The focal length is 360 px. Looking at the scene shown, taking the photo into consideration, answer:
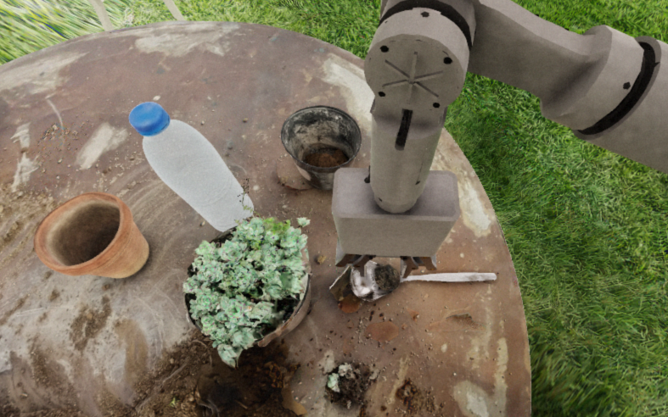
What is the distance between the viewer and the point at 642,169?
4.286 ft

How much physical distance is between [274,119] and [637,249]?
1.306 metres

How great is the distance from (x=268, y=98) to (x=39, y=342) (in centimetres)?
50.8

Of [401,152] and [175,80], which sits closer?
[401,152]

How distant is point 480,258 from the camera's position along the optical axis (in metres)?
0.535

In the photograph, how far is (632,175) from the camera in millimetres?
1311

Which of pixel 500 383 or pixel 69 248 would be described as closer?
pixel 500 383

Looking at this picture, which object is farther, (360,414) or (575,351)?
(575,351)

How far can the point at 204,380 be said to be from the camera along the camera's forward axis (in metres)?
0.461

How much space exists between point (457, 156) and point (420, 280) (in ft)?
0.785

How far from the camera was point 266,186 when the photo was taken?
0.602 m

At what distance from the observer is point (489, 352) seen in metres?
0.479

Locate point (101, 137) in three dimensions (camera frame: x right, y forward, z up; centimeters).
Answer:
(-41.8, 68.2, 13.0)

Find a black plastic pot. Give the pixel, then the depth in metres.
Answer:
(310, 127), 0.585 metres

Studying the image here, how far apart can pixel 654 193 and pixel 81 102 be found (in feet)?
5.879

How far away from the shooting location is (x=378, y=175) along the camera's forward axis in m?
0.228

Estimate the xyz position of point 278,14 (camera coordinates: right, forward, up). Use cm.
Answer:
(-28.9, 190.9, 103.8)

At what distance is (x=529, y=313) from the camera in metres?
1.132

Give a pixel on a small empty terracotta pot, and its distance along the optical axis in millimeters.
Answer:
(87, 218), 531 millimeters
